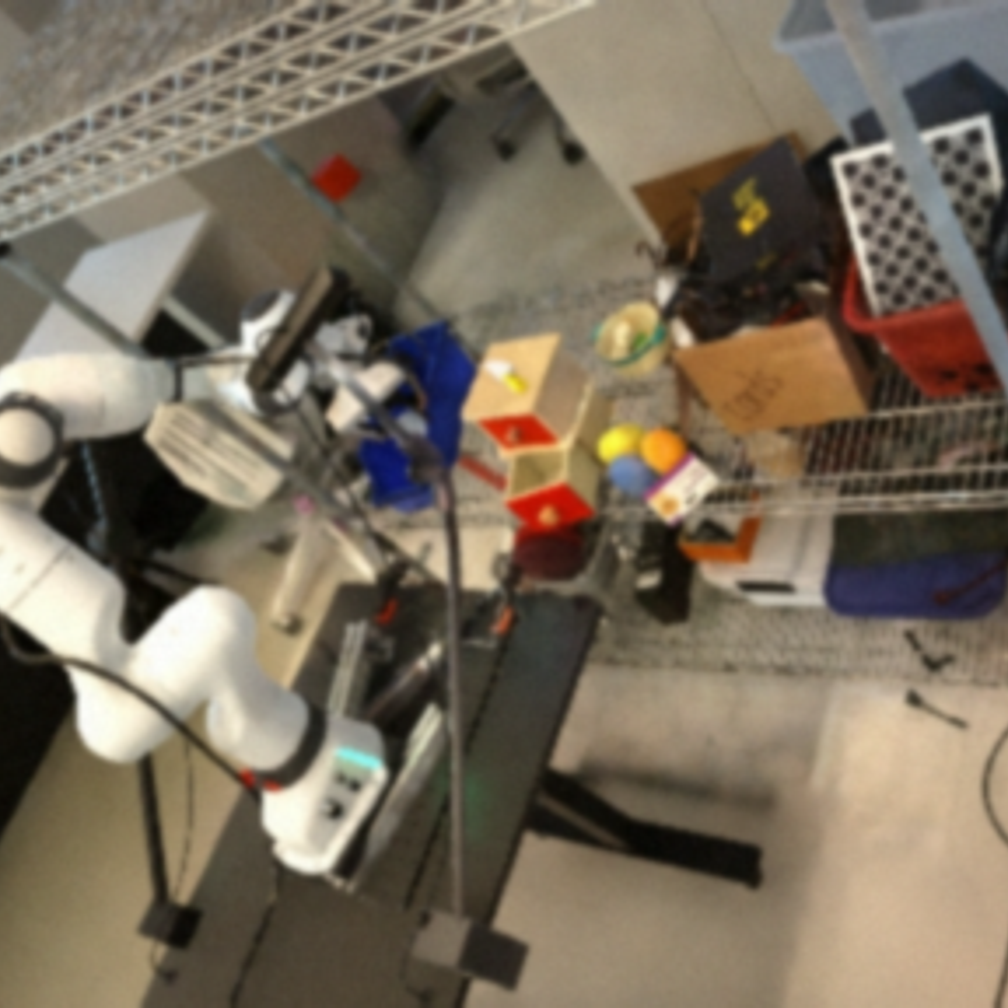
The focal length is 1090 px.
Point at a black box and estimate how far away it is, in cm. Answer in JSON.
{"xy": [778, 169], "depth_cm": 155.8}
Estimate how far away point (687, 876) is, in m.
2.140
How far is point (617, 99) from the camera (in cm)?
252.9
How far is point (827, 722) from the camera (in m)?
2.157
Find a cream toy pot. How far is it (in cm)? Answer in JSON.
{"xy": [607, 344], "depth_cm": 193.7}
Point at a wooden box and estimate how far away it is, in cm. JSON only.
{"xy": [547, 379], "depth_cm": 167.6}
